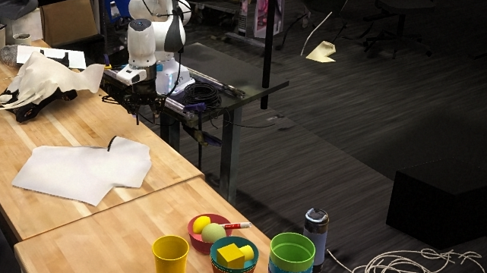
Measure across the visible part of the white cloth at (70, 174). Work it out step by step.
Physical size ~ 43.3 cm
Opposite edges: (11, 183), (151, 164)
Apparent size = sqrt((151 - 11)**2 + (183 - 164)**2) = 141 px
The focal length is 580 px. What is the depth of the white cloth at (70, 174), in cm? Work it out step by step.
Depth = focal length * physical size / apparent size = 580 * 43.3 / 141 = 178.1 cm
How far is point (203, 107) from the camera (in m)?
2.122
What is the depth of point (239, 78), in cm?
249.4
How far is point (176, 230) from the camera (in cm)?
160.0
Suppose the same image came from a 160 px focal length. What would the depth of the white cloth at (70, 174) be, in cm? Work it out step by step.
Depth = focal length * physical size / apparent size = 160 * 43.3 / 141 = 49.1 cm
